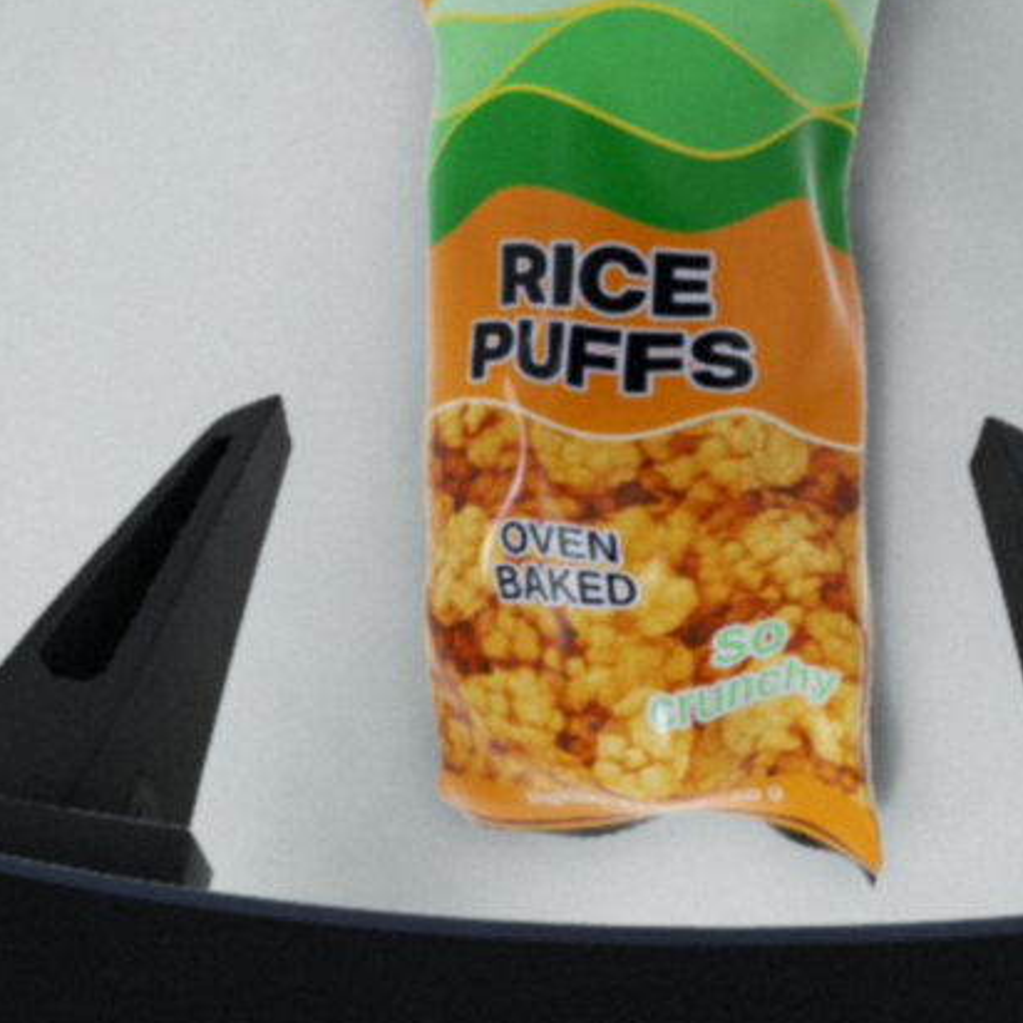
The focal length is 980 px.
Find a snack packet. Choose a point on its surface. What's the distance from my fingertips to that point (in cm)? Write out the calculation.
Where the fingertips would meet: at (643, 442), depth ≈ 12.6 cm
Snack packet: at (564, 408), depth ≈ 16.3 cm
Forward = object depth - fingertip depth = 16.3 - 12.6 = 3.7 cm
Right of the fingertips ≈ -1.1 cm
Down from the fingertips ≈ -0.9 cm
Distance = √(forward² + right² + down²) = √(3.7² + (-1.1)² + (-0.9)²) = 4.0 cm
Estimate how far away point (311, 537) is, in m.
0.222
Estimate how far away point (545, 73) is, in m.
0.151
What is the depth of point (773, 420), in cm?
16.1
